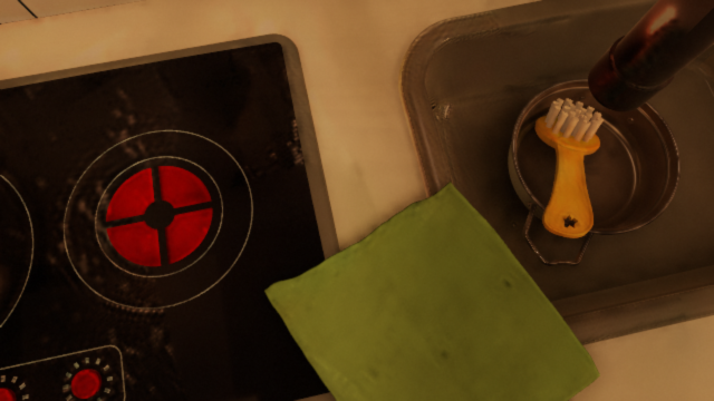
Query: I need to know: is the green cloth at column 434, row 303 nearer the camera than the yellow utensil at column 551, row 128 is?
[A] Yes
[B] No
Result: A
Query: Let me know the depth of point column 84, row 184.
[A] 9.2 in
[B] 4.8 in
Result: A
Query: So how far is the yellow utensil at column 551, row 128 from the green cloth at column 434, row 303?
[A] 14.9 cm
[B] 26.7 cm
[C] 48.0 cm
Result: A
